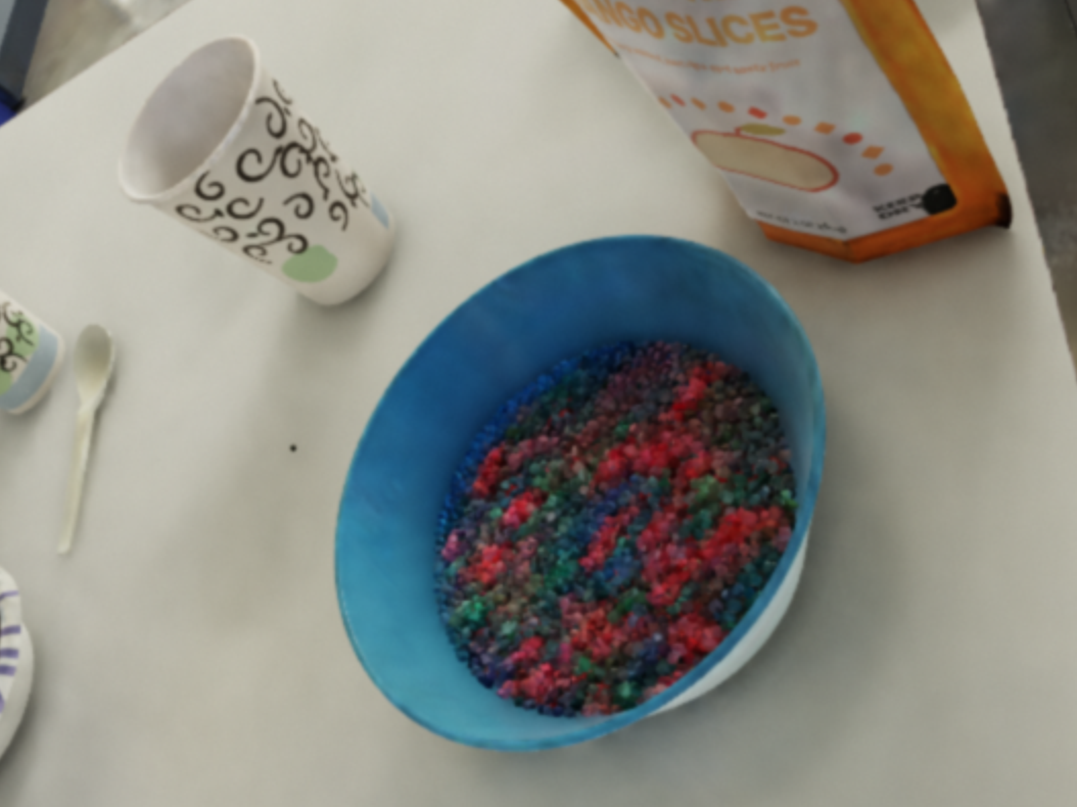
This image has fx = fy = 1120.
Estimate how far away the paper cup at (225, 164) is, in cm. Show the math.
Physical size ≈ 13.2 cm
Edges: (159, 81), (336, 304)
Size in pixels = √((336 − 159)² + (304 − 81)²) = 285 px
Depth = focal length × physical size ÷ size in pixels = 1120 × 13.2 ÷ 285 = 51.9 cm
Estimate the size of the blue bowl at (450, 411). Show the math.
Physical size ≈ 17.3 cm
Edges: (524, 751), (635, 235)
Size in pixels = √((635 − 524)² + (751 − 235)²) = 528 px
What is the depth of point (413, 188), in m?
0.569
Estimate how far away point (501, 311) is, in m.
0.409
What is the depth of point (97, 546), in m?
0.603
